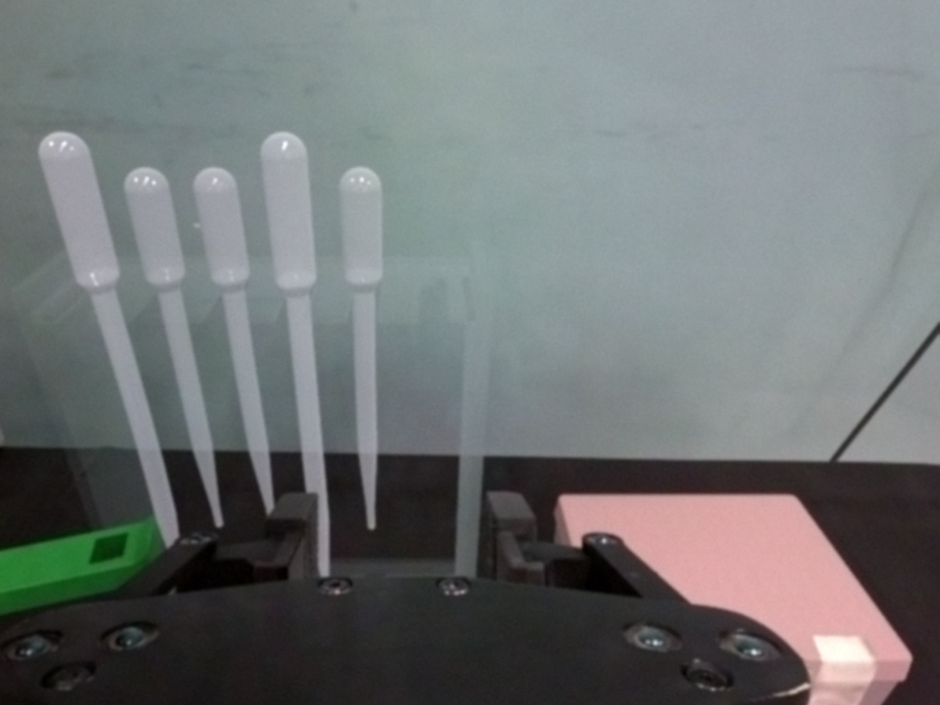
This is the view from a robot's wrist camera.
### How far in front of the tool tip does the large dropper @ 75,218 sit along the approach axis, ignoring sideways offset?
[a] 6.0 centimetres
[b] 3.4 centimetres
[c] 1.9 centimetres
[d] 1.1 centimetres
a

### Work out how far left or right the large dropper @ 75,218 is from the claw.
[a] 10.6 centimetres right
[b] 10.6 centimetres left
b

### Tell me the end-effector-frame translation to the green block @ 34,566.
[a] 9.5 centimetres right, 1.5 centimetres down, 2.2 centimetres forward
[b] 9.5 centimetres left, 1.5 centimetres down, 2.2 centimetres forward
b

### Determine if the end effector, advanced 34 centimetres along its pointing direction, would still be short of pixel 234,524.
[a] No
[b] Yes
a

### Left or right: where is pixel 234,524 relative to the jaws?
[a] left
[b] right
a

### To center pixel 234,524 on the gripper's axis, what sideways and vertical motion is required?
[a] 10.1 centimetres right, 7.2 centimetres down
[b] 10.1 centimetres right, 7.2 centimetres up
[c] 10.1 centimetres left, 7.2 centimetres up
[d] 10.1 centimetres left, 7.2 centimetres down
d

